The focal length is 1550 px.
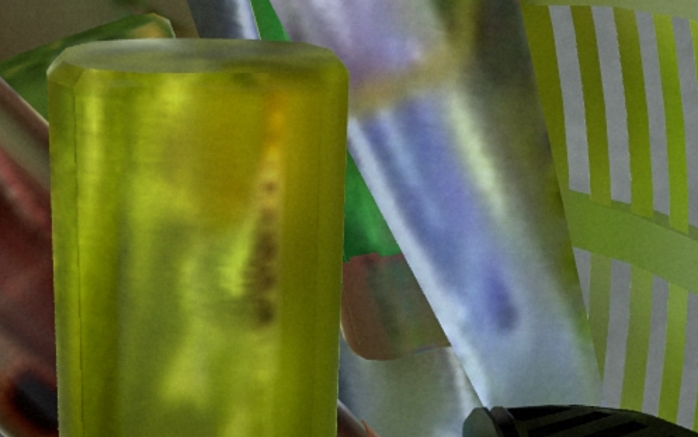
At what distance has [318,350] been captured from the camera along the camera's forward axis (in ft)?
0.381

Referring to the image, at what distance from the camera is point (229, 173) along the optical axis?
109mm

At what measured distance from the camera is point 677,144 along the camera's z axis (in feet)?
0.466

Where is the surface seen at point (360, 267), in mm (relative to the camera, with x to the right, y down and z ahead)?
(1, 4, 138)

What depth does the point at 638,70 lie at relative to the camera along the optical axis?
5.63 inches

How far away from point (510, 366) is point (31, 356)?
0.133 feet

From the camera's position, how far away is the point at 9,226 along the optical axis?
12.0 centimetres

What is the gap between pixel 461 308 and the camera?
0.432 ft

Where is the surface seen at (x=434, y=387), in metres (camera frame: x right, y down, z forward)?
(0.008, 0.017, 0.155)

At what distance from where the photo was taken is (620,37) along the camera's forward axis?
14.3 centimetres

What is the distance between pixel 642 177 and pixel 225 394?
2.04 inches

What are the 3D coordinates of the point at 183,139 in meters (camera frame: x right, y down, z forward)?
(-0.012, -0.005, 0.107)

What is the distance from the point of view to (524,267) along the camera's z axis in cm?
13.1

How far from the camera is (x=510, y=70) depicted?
12.4 cm
